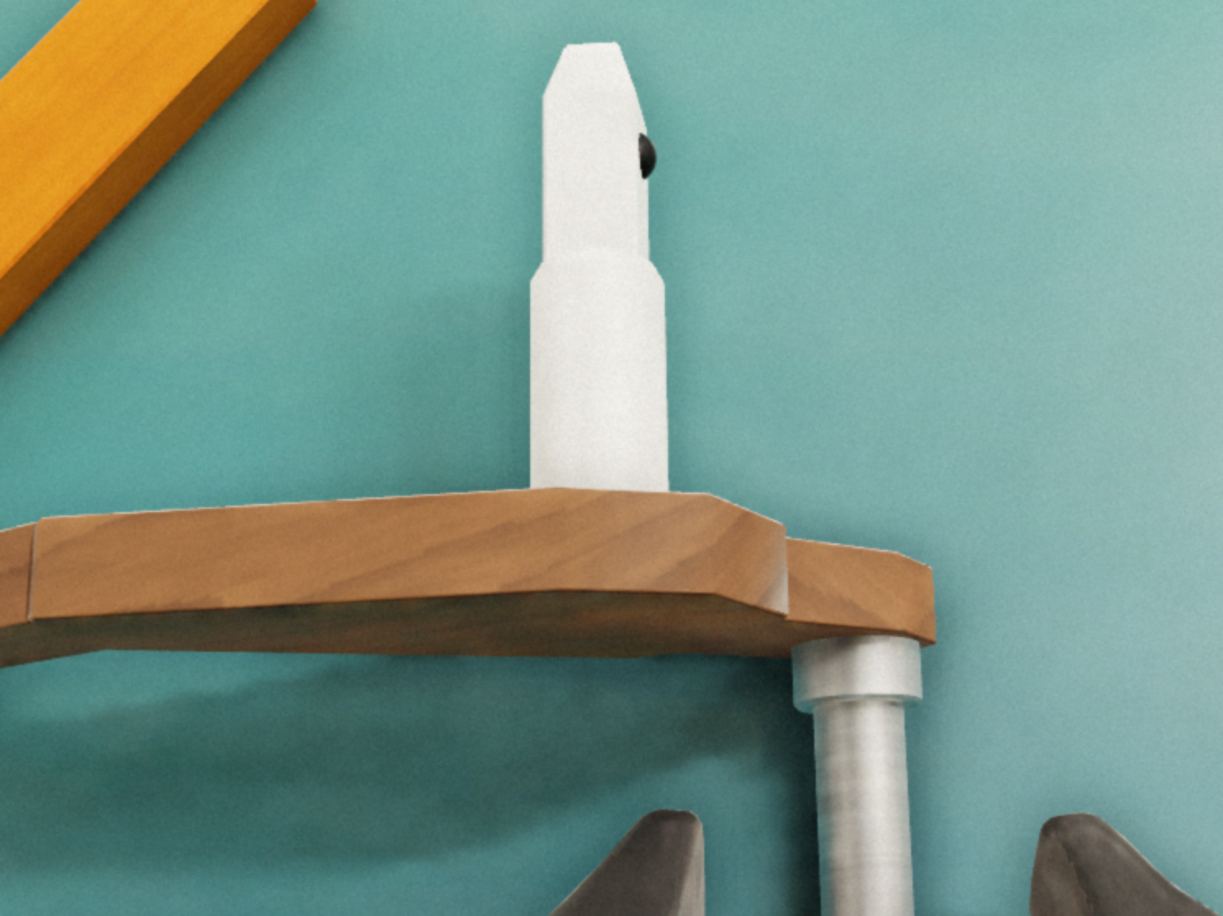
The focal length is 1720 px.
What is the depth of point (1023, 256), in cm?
15.2
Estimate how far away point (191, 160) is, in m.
0.158
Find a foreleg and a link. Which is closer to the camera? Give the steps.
Foreleg: at (265, 563), depth ≈ 11.2 cm
Link: at (145, 86), depth ≈ 15.3 cm
Depths: 11.2 < 15.3
Closer: foreleg
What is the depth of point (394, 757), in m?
0.139
